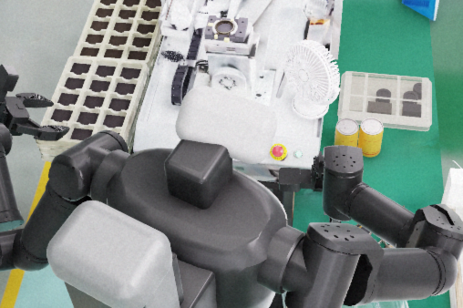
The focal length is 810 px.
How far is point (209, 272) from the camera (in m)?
1.247
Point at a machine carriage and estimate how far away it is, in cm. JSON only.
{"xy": [238, 53], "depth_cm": 187.1}
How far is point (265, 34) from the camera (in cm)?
216.0
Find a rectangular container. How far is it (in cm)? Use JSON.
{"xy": [372, 91], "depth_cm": 212.1}
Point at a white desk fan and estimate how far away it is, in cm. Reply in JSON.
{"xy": [308, 73], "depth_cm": 189.1}
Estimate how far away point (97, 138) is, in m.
1.457
